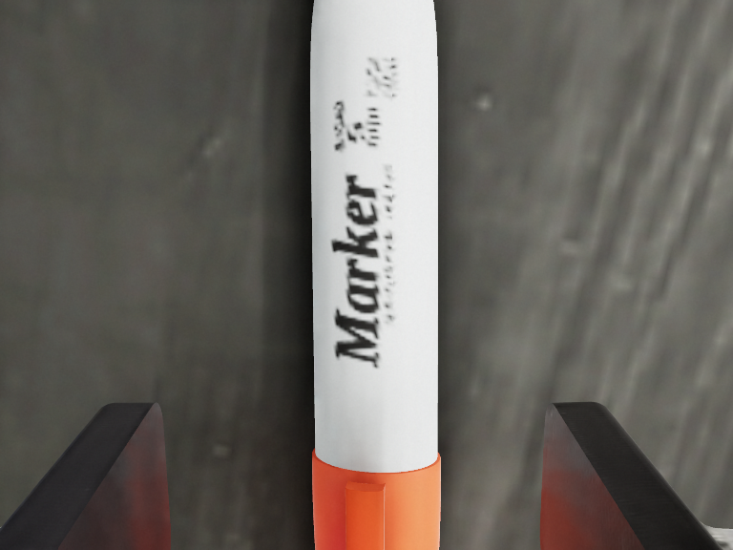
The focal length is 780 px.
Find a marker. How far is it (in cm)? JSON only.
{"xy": [366, 432], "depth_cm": 12.7}
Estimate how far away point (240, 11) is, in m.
0.131
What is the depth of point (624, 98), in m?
0.133
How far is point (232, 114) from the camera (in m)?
0.134
